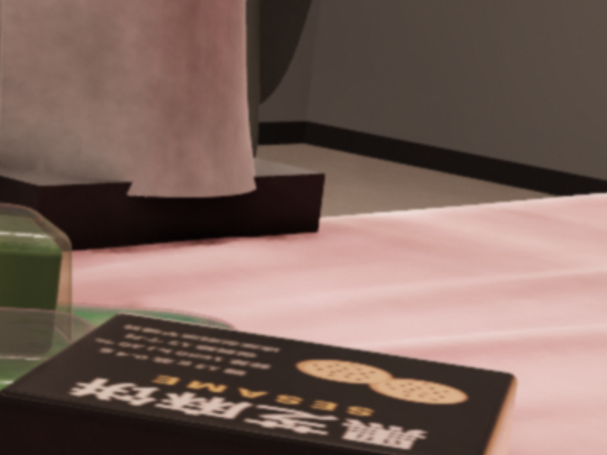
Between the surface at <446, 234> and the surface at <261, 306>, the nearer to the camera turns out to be the surface at <261, 306>.
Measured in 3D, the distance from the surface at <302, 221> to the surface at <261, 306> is 171 mm.
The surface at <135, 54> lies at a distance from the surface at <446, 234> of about 199 mm.
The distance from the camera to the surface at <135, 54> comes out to 813 mm.
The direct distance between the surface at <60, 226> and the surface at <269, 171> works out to 131 mm.
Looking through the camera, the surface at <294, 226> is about 896 mm away.
